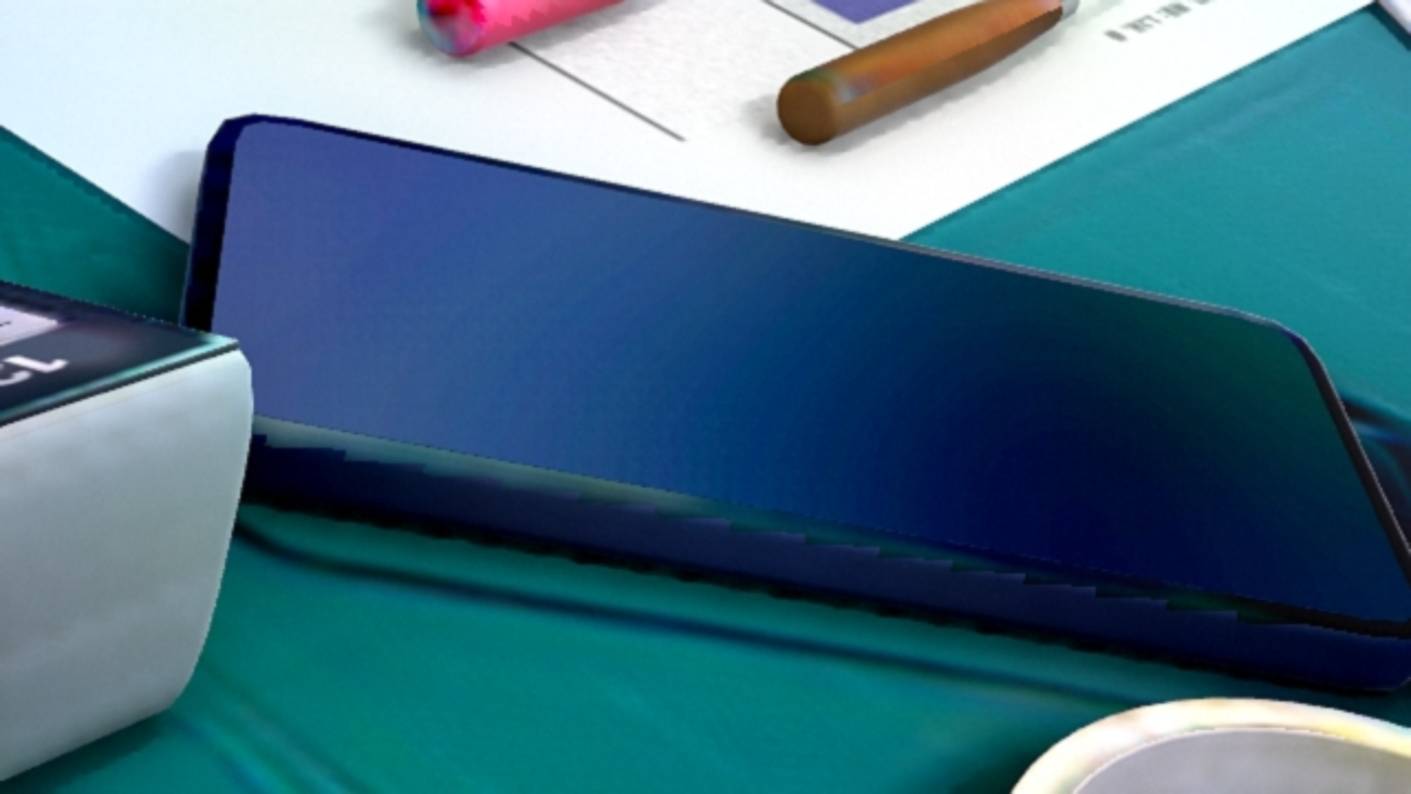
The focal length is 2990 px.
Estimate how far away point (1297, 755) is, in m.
0.331
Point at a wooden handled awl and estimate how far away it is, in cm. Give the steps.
Position in the image: (944, 47)
Edges: (914, 26), (942, 90)
Span in the image = sqrt((942 - 914)**2 + (90 - 26)**2) = 70 px
Physical span ~ 1.1 cm
Depth = focal length * physical span / span in the image = 2990 * 1.1 / 70 = 47.0 cm
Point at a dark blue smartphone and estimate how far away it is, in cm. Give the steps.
Position in the image: (1257, 508)
Edges: (183, 289), (1388, 504)
Span in the image = sqrt((1388 - 183)**2 + (504 - 289)**2) = 1224 px
Physical span ~ 15.3 cm
Depth = focal length * physical span / span in the image = 2990 * 15.3 / 1224 = 37.4 cm
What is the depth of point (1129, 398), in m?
0.386
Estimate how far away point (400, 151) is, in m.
0.390
